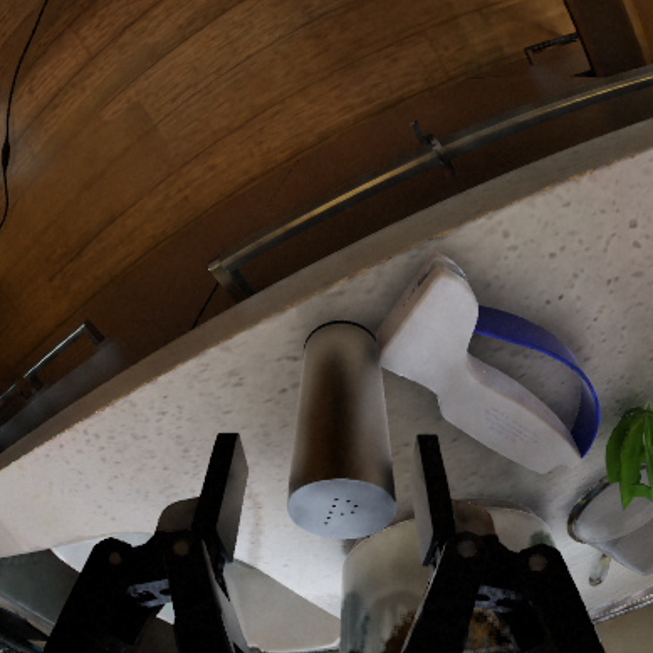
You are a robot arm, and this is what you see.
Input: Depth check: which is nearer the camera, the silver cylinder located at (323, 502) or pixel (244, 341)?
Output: The silver cylinder located at (323, 502) is closest.
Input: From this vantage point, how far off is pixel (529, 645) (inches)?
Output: The depth is 3 in.
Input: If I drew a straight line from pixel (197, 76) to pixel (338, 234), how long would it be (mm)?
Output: About 887 mm, straight-line.
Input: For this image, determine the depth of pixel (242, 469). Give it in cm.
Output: Around 13 cm.
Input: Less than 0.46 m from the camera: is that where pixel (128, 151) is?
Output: no
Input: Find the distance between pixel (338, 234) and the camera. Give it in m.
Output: I'd estimate 0.27 m.
